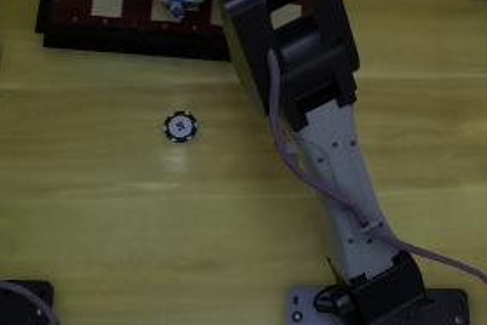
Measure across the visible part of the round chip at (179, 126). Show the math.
True size ~ 4.1 cm
Edges: (163, 126), (198, 126)
Apparent size = 198 - 163 = 35 px
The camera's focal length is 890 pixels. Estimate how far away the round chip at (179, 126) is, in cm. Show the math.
Distance = focal length * true size / apparent size = 890 * 4.1 / 35 = 104.3 cm
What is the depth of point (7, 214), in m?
1.025
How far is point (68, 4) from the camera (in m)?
1.073
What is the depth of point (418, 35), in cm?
111.2
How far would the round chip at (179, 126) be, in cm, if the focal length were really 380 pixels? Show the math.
Distance = focal length * true size / apparent size = 380 * 4.1 / 35 = 44.5 cm
